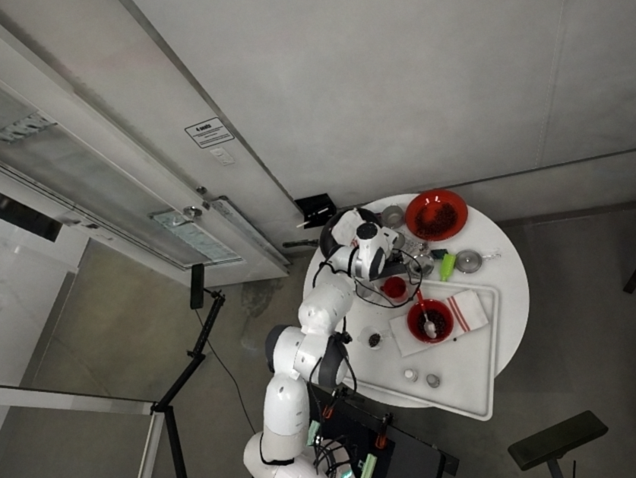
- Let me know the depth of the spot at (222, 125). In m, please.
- around 1.46 m
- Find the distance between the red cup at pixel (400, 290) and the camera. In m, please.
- around 1.47 m
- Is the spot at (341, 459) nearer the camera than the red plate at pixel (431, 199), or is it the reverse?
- the spot at (341, 459)
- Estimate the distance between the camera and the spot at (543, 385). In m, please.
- around 1.76 m
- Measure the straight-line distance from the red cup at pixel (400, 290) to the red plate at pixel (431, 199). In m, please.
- around 0.45 m
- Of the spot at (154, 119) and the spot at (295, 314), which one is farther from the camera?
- the spot at (295, 314)
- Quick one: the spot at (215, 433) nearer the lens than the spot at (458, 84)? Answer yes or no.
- no
